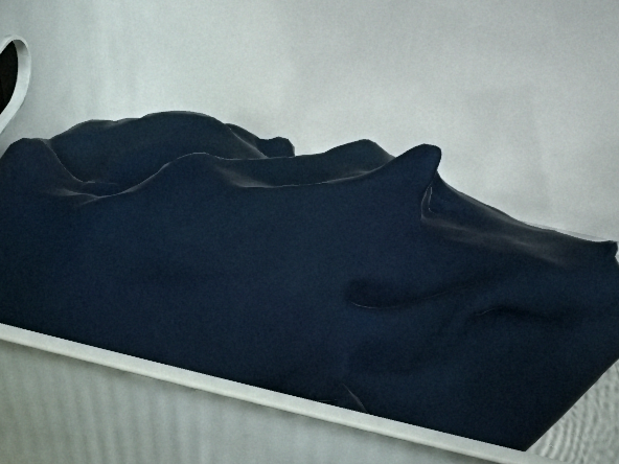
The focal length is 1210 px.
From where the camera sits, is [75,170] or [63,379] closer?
[63,379]

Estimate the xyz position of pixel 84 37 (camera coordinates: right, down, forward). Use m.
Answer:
(-0.115, -0.100, 0.618)

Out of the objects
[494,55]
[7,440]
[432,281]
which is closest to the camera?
[7,440]

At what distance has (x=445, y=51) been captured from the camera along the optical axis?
0.595m

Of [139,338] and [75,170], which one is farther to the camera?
[75,170]

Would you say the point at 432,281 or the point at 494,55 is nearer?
the point at 432,281

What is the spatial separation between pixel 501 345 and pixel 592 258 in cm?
4.7

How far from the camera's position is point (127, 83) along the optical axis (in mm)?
658

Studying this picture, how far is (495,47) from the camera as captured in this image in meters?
0.587

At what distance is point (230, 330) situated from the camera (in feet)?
1.514

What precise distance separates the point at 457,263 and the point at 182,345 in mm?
109

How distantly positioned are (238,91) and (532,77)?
155mm

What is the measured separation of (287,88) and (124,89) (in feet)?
0.304

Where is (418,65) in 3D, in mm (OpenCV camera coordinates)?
(55, -83, 604)

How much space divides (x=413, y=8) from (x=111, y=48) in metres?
0.165

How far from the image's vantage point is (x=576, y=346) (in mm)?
438

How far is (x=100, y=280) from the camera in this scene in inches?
18.55

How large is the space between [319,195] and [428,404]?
0.300 feet

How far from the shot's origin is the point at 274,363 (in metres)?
0.456

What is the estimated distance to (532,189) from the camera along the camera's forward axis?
63.5 cm

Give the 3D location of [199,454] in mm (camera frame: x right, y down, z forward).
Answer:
(-35, 71, 389)

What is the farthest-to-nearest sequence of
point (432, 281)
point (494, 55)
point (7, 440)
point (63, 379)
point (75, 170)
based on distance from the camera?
point (494, 55), point (75, 170), point (432, 281), point (7, 440), point (63, 379)

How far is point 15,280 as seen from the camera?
484mm
